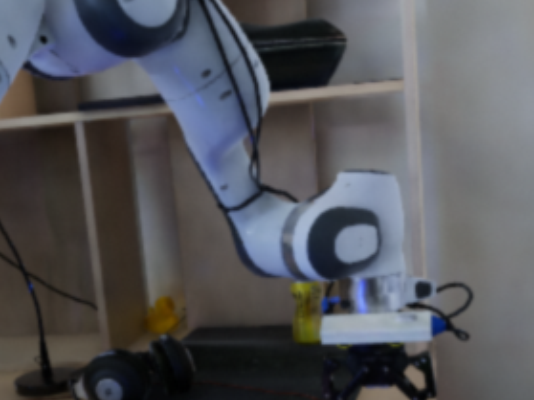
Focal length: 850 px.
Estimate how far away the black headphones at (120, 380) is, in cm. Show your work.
Physical size ≈ 20.7 cm
Endpoints: (71, 397), (190, 357)
Size in pixels = √((190 − 71)² + (397 − 357)²) = 126 px
Depth = focal length × physical size / size in pixels = 850 × 20.7 / 126 = 139.6 cm
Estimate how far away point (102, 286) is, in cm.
162.4
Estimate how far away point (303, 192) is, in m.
1.73
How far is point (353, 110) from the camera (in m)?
1.72
